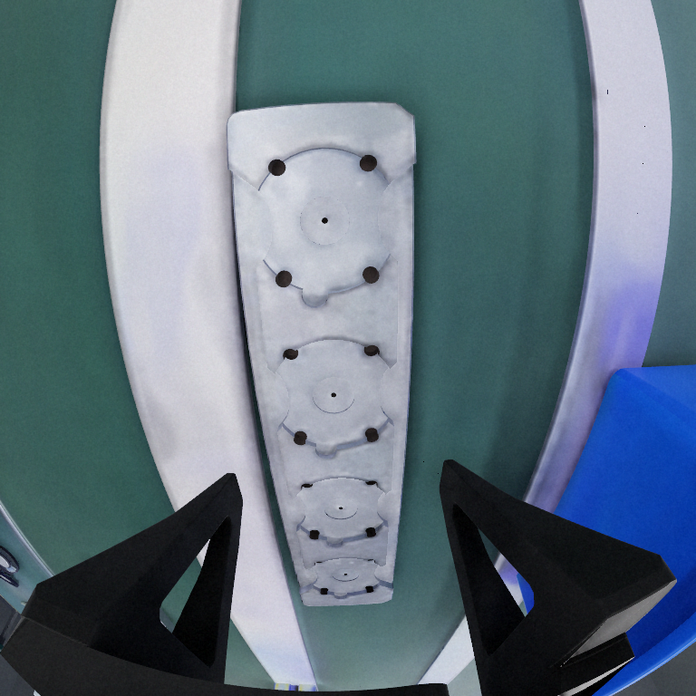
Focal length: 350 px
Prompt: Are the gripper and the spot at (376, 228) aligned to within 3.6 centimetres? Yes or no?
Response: no

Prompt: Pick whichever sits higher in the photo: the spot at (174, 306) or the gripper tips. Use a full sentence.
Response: The spot at (174, 306) is higher in the photo.

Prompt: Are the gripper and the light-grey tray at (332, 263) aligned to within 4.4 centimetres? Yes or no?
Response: no

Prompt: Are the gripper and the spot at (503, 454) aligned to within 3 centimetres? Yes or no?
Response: no

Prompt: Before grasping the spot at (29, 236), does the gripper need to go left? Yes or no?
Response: yes

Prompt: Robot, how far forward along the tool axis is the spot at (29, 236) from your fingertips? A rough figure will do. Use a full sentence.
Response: The axial distance from the jaws to the spot at (29, 236) is 2 centimetres.

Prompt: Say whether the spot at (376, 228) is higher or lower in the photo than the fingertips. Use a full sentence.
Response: The spot at (376, 228) is higher in the photo.

